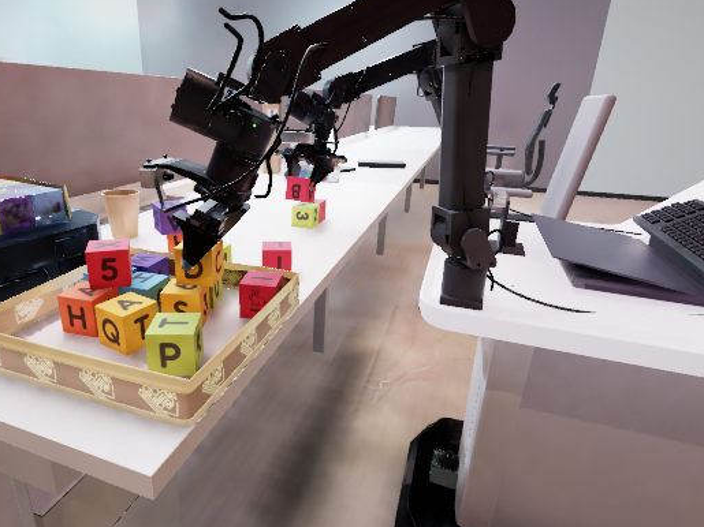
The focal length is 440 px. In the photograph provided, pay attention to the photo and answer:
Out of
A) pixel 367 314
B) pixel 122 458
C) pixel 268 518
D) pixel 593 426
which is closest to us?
pixel 122 458

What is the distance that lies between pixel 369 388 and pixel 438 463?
569 millimetres

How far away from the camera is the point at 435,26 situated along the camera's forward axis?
22.64 inches

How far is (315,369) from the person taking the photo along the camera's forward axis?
179.6 centimetres

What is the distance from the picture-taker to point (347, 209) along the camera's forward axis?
4.027 ft

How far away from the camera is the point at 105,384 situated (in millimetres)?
390

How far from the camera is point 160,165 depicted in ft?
1.635

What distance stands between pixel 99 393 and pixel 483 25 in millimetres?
566

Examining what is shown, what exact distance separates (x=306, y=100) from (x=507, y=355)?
0.657 metres

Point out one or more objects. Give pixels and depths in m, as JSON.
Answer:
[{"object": "paper cup", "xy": [118, 200], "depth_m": 0.826}, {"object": "container", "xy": [131, 385], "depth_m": 0.382}, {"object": "yellow block", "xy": [137, 314], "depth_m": 0.477}]

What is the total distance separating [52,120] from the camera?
916 mm

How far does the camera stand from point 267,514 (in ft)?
3.781

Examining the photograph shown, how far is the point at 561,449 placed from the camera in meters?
0.924

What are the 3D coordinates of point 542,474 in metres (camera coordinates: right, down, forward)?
(0.367, 0.419, 0.951)

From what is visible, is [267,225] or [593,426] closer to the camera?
[593,426]

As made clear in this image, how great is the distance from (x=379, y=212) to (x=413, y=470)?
2.233 ft

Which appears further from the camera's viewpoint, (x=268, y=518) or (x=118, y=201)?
(x=268, y=518)

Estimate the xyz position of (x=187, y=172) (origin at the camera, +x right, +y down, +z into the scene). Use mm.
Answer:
(-196, -108, 501)
